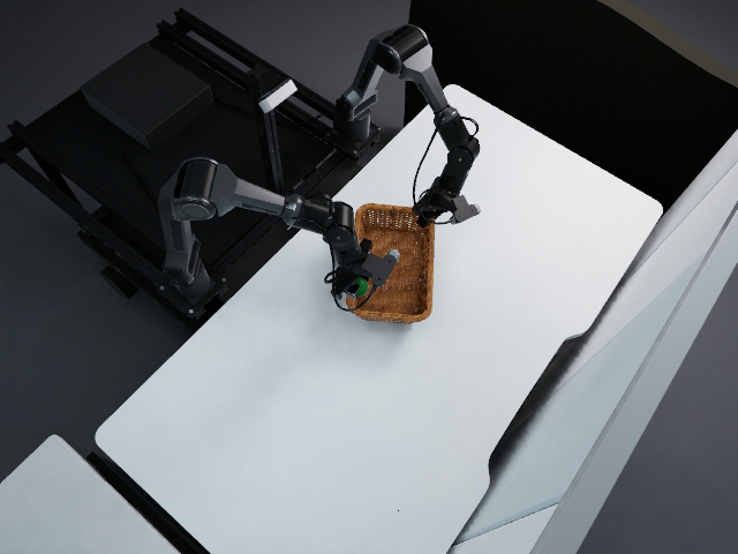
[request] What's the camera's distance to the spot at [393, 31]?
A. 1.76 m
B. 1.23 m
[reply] B.
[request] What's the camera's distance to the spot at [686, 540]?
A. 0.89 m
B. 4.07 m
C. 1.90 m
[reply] C.
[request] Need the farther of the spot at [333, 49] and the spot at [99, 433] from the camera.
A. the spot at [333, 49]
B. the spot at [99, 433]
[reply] A.
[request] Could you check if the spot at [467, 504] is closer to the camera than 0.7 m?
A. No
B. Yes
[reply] A.
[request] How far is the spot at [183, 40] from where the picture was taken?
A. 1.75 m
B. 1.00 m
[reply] A.
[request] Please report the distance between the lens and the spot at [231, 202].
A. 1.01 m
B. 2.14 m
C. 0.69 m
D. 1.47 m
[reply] A.
